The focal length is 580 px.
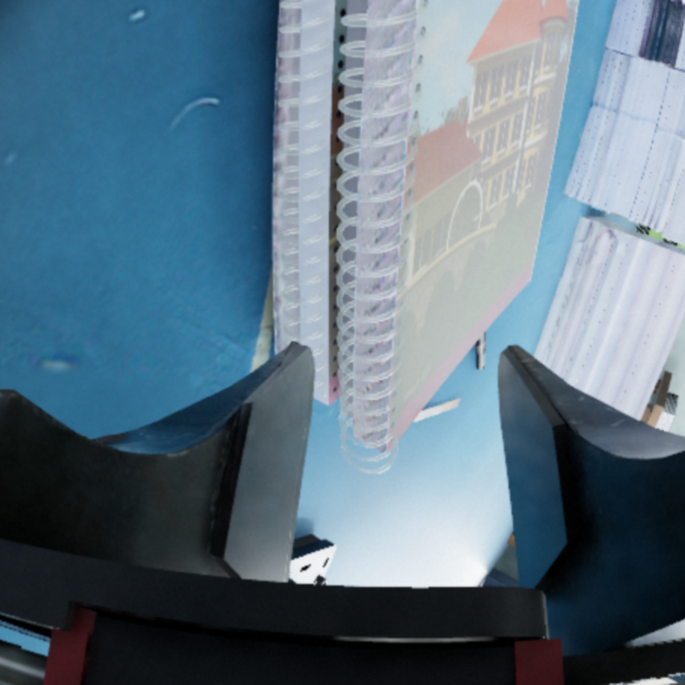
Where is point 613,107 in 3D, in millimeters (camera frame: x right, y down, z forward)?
(344, -300, 645)

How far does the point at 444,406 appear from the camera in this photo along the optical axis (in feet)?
2.024

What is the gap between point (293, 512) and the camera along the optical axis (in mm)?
132

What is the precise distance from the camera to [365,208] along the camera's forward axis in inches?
8.89

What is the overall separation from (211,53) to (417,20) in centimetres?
8.4

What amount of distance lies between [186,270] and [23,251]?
0.080 m

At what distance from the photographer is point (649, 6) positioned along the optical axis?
0.582 m

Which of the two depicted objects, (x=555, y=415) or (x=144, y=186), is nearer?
(x=555, y=415)

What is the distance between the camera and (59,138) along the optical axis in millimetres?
171

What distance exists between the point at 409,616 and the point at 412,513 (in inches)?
27.69

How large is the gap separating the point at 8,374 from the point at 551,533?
7.40 inches

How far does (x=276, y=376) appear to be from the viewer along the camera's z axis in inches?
4.58

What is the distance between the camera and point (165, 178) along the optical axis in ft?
0.706

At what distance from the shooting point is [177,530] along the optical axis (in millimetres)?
74

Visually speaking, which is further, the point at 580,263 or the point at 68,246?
the point at 580,263

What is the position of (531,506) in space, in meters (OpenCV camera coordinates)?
(0.037, 0.033, 0.107)

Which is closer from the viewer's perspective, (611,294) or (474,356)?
(474,356)
